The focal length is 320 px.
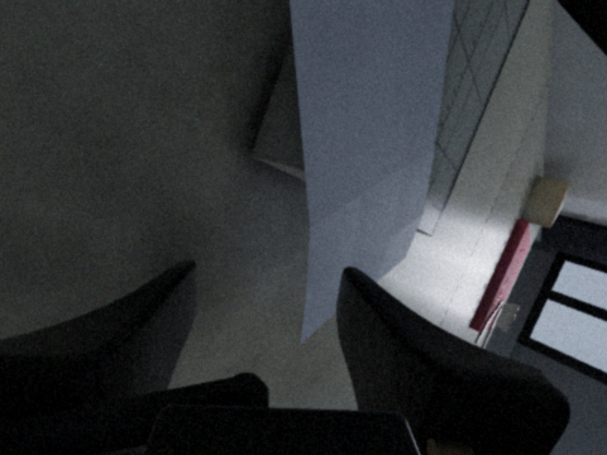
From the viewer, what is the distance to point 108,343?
0.181 ft

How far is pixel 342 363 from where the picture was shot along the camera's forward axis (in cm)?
30.1

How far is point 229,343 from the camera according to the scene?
170mm

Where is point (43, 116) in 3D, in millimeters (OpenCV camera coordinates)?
(-71, -30, 81)

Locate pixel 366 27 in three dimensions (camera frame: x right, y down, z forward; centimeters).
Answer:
(2.1, -6.9, 11.1)

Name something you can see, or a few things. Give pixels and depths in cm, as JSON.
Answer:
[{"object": "beige block", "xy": [544, 205], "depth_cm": 89.2}]

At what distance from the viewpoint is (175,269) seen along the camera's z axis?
10.0cm

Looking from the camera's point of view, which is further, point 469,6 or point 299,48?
point 469,6

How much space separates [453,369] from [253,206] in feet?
0.371

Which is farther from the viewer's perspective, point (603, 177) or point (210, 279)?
point (603, 177)

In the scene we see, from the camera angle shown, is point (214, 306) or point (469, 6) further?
point (469, 6)

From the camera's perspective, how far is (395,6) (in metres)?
0.119

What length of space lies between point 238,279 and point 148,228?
0.057 meters

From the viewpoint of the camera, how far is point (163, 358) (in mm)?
86

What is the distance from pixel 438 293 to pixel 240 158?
1.476 feet

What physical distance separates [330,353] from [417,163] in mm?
177

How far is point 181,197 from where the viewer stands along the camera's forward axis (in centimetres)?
12.0

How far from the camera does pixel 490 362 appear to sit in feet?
0.198
